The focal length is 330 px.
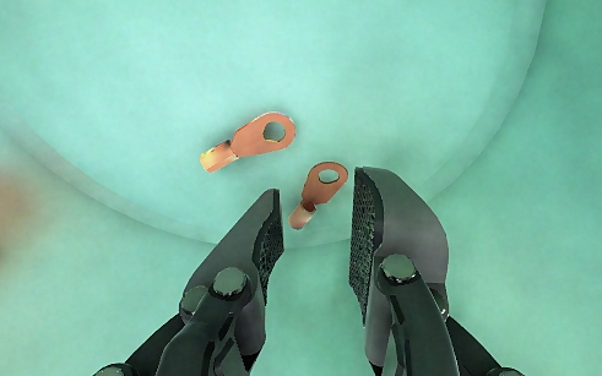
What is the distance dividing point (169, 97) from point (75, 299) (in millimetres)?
95

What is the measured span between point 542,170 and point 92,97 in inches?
6.22

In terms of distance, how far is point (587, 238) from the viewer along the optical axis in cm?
9.2

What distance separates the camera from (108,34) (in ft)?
0.345

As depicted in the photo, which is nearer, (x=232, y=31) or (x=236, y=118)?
(x=232, y=31)

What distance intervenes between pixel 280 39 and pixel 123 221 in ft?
0.384

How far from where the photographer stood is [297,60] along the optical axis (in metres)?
0.106

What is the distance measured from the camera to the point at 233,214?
0.165m

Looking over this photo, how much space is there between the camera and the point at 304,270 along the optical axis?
171mm

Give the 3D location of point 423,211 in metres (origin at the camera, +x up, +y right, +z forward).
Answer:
(-0.006, 0.033, 0.087)

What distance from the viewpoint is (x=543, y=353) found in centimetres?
10.5

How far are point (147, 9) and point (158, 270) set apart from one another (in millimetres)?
117

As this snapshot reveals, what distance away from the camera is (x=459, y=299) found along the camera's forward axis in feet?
0.422

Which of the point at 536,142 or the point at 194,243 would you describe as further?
the point at 194,243

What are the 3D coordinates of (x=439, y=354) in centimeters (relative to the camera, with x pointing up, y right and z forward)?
(-3.1, 2.7, 6.4)

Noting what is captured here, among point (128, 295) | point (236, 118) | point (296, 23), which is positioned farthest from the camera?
point (128, 295)

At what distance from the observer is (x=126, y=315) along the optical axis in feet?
0.514
